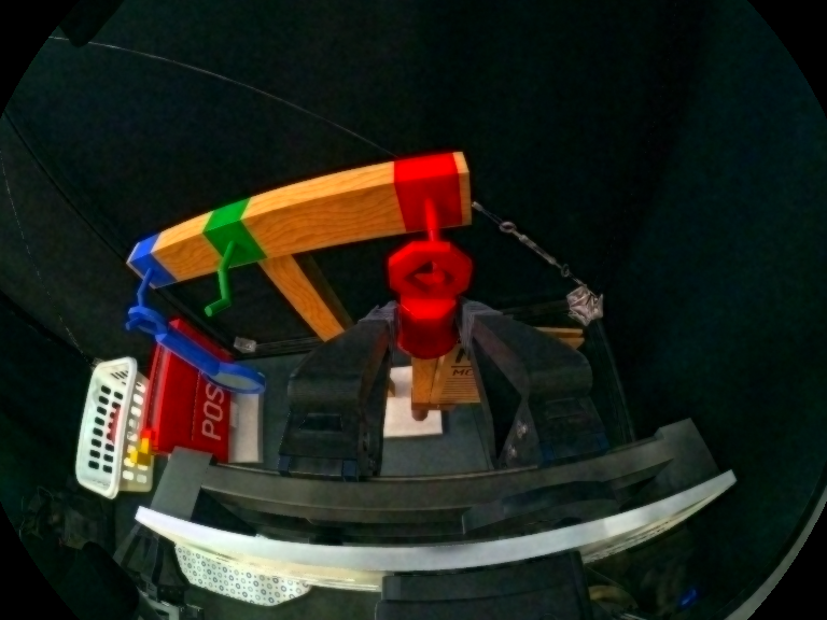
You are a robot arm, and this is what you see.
By how much should the gripper move forward to bring its tips level with the magnifying glass at x=209, y=364 (cm)? -> 2.8 cm
Do I correct left or right to get aligned with the hanging stand at x=350, y=214? -> Left
How far must I push the gripper forward so the fingertips line up with the hanging stand at x=350, y=214 (cm)? -> 2.8 cm
